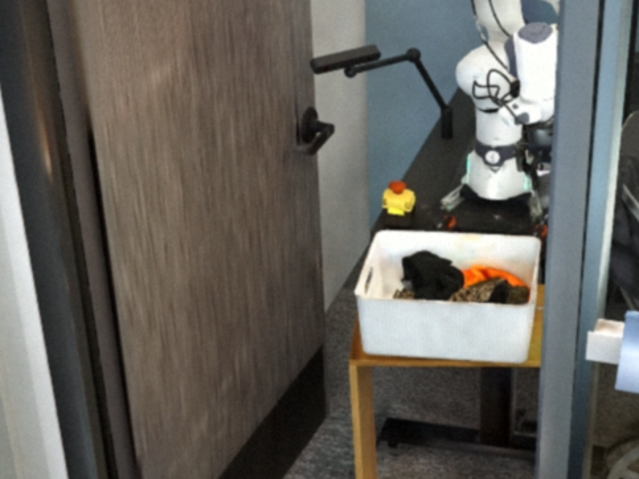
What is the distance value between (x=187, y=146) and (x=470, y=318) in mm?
702

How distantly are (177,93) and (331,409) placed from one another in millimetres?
1449

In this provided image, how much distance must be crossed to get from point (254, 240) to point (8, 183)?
2.791ft

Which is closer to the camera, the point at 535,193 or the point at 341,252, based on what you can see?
the point at 535,193

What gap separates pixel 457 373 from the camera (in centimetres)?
409.9

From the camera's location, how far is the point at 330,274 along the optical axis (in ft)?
14.412

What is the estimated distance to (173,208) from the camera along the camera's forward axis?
2.878 m

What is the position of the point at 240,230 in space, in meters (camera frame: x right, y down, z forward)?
(-0.183, -0.020, 3.186)

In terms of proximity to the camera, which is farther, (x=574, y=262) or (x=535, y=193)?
(x=535, y=193)

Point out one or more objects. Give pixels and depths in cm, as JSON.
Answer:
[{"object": "black cloth", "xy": [434, 282], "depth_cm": 312.3}, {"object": "white plastic basket", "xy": [426, 332], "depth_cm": 298.7}, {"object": "yellow emergency stop button", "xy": [404, 199], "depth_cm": 336.2}]

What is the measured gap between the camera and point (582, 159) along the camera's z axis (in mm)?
2075

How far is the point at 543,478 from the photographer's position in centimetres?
241.6

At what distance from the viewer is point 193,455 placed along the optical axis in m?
3.186

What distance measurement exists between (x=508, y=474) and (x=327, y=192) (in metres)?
1.065

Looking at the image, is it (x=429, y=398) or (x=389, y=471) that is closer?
(x=389, y=471)

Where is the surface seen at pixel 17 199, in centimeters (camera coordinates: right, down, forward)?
(-55.4, -7.4, 254.4)

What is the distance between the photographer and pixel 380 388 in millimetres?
4053

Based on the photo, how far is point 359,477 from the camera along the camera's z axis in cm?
322.2
